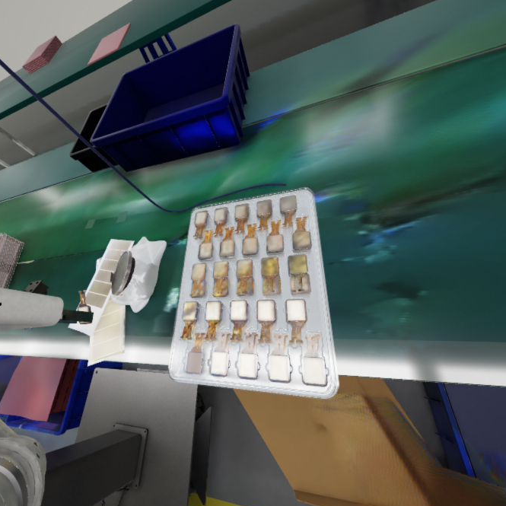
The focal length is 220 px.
Edge to edge, how wide is the tray at <278, 227>?
It measures about 0.294 metres.
What's the z-distance of the tray at <278, 227> from the camera?
The depth is 0.462 metres.
